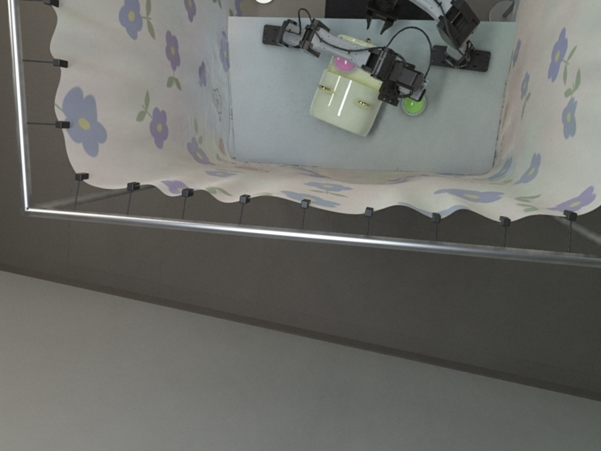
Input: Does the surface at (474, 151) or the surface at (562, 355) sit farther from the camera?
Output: the surface at (562, 355)
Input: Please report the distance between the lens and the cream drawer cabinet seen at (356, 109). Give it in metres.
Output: 1.67 m
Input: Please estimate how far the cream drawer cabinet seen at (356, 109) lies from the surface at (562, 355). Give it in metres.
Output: 1.86 m
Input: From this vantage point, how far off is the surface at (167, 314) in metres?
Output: 2.85 m
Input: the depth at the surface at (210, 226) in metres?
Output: 0.95 m
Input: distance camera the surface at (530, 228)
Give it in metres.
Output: 2.57 m
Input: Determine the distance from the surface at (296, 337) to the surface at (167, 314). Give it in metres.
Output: 0.73 m
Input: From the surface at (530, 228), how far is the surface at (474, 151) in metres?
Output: 0.93 m
